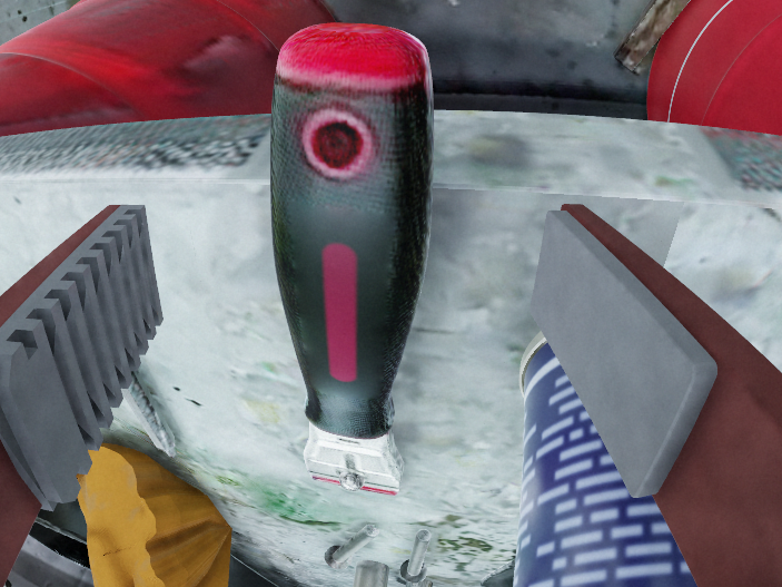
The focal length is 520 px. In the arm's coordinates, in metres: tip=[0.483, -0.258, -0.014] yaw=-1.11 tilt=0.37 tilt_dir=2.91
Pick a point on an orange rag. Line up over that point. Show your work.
Orange rag: at (165, 518)
Where the gripper would land: (367, 207)
Gap right in the picture ≈ -0.089 m
Gap up in the picture ≈ -0.195 m
Picture right, in the arm's axes = (cos(yaw), sin(yaw)) = (cos(-1.11), sin(-1.11)) = (0.445, -0.896)
Picture up, in the arm's axes = (-sin(yaw), cos(yaw)) = (0.896, 0.445)
Move = gap right × picture right + gap up × picture up = -0.089 × (0.445, -0.896) + (-0.195) × (0.896, 0.445) = (-0.214, -0.007) m
Target = tip + move = (0.483, -0.258) + (-0.214, -0.007) = (0.269, -0.265) m
Length of the move = √((-0.214)² + (-0.007)²) = 0.214 m
Lined up to begin with (within 0.02 m)? 0.214 ≥ 0.02, so no
